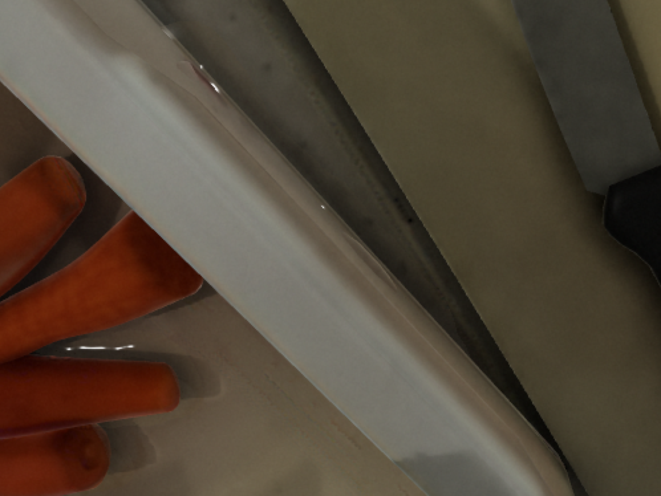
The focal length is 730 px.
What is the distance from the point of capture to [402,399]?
13.3 centimetres

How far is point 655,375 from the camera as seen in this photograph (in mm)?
206

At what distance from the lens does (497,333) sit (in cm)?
21.4

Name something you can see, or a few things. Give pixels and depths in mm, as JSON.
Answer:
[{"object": "long orange carrot", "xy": [4, 239], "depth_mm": 231}]

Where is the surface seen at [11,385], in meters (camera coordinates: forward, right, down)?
(0.256, -0.108, 0.048)

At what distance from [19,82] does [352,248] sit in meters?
0.104

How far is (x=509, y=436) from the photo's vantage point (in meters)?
0.145

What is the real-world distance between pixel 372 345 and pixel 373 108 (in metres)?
0.086

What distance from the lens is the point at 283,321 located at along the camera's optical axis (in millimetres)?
133

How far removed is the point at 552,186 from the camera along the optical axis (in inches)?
7.59

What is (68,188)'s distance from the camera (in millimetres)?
232

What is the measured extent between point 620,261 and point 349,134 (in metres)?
0.085

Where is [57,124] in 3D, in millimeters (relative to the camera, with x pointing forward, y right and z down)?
(129, -45, -20)

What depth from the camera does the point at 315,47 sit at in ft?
0.642
